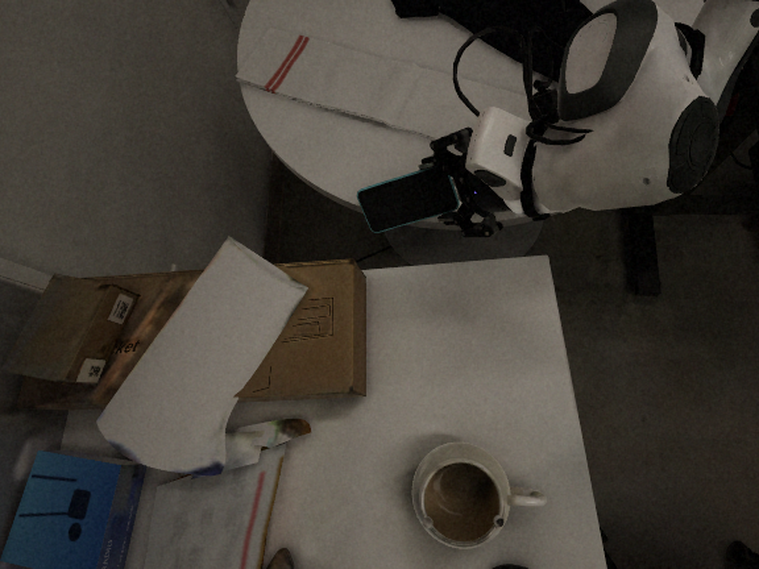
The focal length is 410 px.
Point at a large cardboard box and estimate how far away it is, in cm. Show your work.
Pixel: (332, 365)
Endpoints: (299, 262), (299, 400)
Span in the image = 400 − 262 = 138 px
Physical span ≈ 18.6 cm
Depth = focal length × physical span / span in the image = 410 × 18.6 / 138 = 55.3 cm
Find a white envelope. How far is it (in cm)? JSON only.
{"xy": [249, 300], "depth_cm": 53.7}
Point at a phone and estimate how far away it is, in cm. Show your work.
Pixel: (382, 216)
Endpoints: (401, 176), (415, 222)
Span in the image = √((415 − 401)² + (222 − 176)²) = 48 px
Physical span ≈ 7.0 cm
Depth = focal length × physical span / span in the image = 410 × 7.0 / 48 = 59.8 cm
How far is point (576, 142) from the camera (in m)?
0.35
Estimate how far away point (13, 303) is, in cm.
54.4
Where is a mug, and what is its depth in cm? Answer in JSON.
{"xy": [456, 497], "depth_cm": 52.5}
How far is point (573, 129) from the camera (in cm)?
35.2
